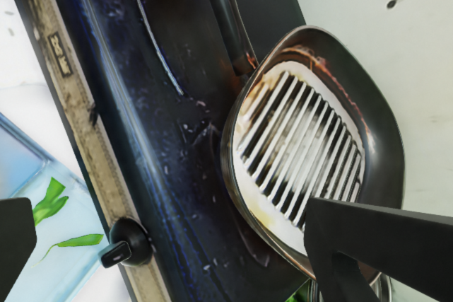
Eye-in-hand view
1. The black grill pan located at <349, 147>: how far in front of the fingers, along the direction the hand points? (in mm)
289 millimetres
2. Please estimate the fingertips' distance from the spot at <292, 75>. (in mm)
310 millimetres
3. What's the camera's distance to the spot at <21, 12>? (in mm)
293 millimetres
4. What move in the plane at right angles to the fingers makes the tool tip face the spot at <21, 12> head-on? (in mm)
193 millimetres to the left; 107 millimetres up
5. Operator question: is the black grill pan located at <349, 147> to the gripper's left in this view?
No
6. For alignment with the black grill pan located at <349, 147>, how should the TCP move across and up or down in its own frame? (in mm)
219 millimetres to the right; 60 millimetres down
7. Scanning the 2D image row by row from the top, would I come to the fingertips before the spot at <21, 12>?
No
